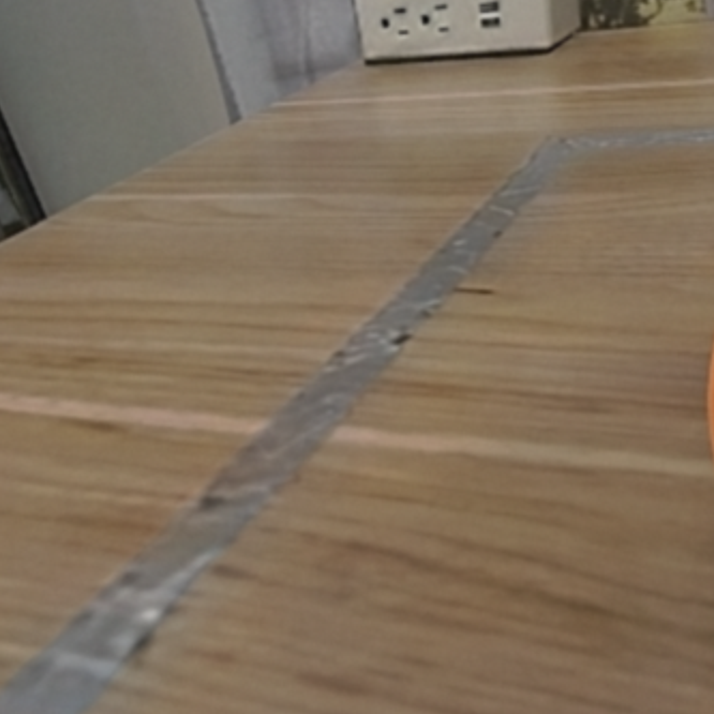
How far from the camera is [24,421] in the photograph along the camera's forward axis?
0.252 meters

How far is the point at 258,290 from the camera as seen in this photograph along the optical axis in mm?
307

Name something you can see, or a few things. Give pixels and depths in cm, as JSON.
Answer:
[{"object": "white power outlet box", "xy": [466, 31], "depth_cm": 60.2}]

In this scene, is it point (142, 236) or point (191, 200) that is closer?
point (142, 236)

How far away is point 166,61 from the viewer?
1.656m

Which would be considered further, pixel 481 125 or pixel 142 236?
pixel 481 125

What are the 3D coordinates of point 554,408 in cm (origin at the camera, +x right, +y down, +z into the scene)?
(4.7, 1.2, 20.3)

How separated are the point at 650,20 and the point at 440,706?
0.596 meters

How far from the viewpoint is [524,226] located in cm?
31.5

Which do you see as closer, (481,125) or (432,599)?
(432,599)

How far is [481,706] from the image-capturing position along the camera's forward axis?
0.423ft

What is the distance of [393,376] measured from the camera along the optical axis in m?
0.233

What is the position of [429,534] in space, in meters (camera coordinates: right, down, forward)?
(0.015, 0.036, 0.170)

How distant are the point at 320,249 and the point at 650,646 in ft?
0.741

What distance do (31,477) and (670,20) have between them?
1.813 ft

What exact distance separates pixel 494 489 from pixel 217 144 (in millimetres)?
375

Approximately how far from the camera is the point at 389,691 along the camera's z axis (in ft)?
0.447

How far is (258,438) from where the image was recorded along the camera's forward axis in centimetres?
21.9
